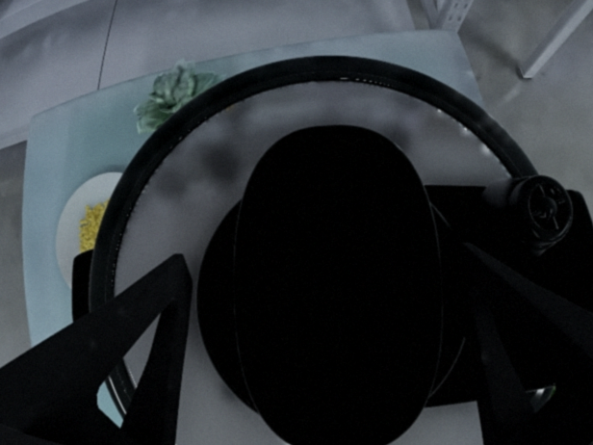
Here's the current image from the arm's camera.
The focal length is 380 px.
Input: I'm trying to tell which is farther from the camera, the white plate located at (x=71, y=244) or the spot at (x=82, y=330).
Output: The white plate located at (x=71, y=244).
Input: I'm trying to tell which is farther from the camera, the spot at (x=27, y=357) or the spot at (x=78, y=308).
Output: The spot at (x=78, y=308).
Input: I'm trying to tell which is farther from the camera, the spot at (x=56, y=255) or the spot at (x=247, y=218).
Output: The spot at (x=56, y=255).
